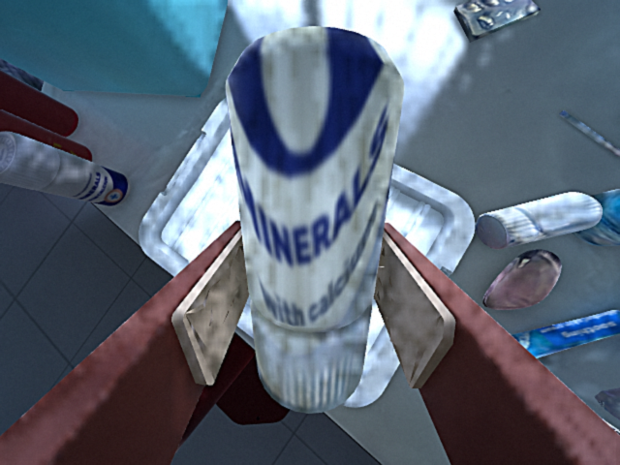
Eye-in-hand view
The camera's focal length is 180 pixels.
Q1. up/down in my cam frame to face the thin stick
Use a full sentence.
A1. To aim directly at the thin stick, the end effector must shift, in its own camera frame, up.

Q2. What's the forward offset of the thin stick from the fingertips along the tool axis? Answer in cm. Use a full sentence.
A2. Projected onto the approach axis, the distance from the fingertips to the thin stick comes to 14 centimeters.

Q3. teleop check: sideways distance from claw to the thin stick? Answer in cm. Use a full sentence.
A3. With respect to the gripper tips, the lateral displacement of the thin stick is 27 centimeters to the right.

